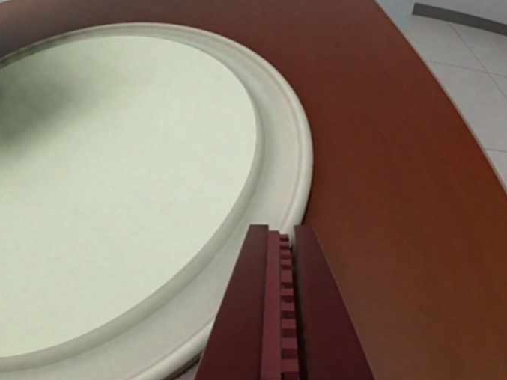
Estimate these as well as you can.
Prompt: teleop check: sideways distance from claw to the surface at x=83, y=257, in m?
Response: About 0.048 metres left.

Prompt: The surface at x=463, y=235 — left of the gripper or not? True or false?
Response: False.

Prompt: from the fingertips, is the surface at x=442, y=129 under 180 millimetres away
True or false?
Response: True.

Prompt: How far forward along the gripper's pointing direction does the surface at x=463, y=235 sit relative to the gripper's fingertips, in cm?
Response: Roughly 2.7 centimetres ahead of the tips.

